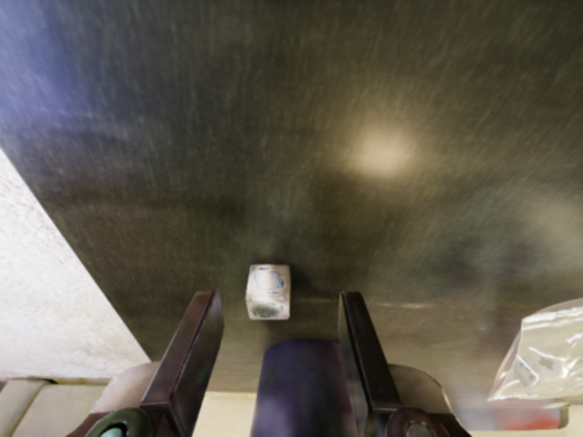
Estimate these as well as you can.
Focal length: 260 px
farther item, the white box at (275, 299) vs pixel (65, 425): pixel (65, 425)
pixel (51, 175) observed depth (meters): 0.081
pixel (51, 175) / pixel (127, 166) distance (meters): 0.025
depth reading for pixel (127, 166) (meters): 0.078
